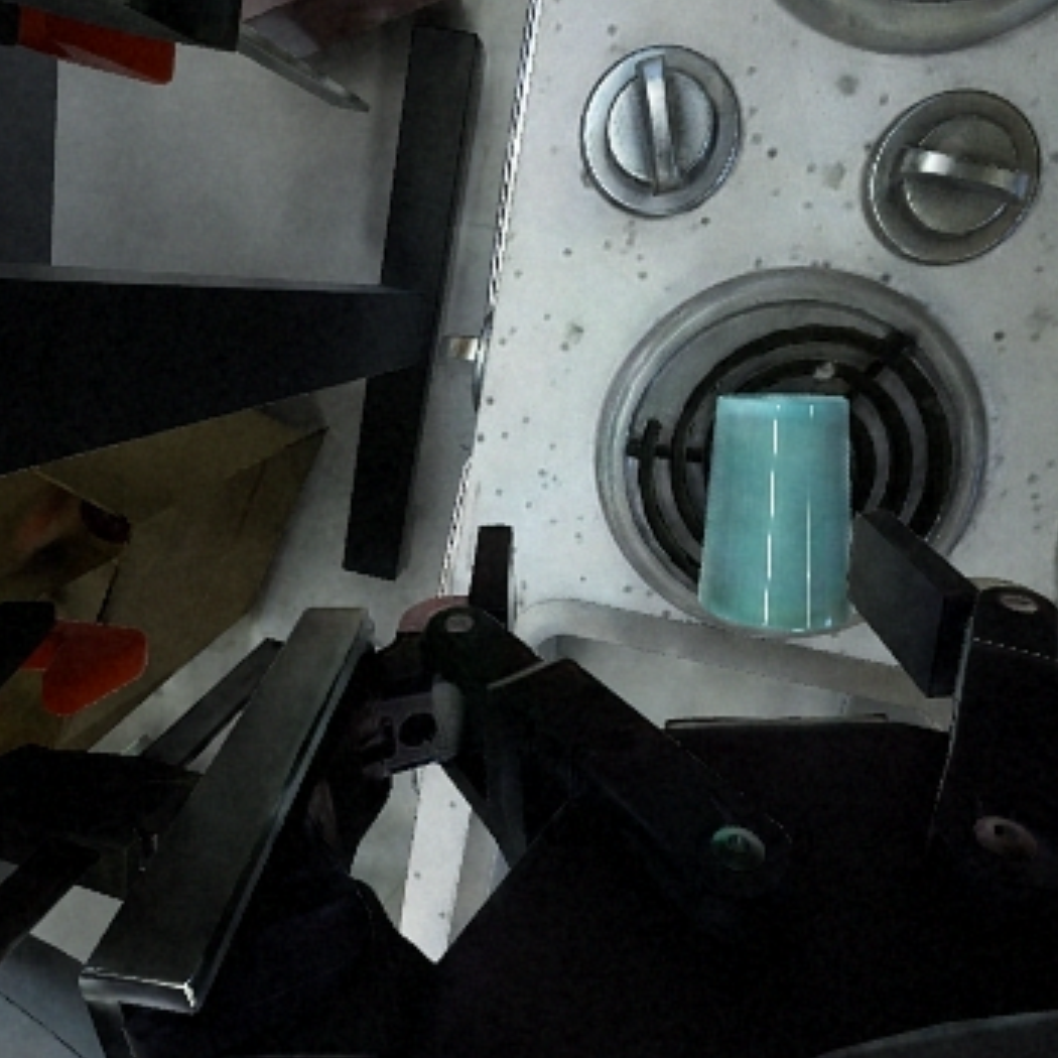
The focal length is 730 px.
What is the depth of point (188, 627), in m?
0.785
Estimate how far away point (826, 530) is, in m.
0.210
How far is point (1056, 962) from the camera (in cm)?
6.2
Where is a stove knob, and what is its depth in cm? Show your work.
Position in the image: (956, 152)
Edges: (930, 127), (984, 226)
Size in the image = sqrt((984 - 930)^2 + (226 - 127)^2) = 113 px
Physical size ≈ 3.5 cm
Distance from the camera = focal length * physical size / size in the image = 730 * 3.5 / 113 = 22.6 cm
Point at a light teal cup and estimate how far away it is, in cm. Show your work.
Position in the image: (778, 572)
Edges: (776, 393), (776, 628)
Size in the image = 628 - 393 = 235 px
Physical size ≈ 6.8 cm
Distance from the camera = focal length * physical size / size in the image = 730 * 6.8 / 235 = 21.1 cm
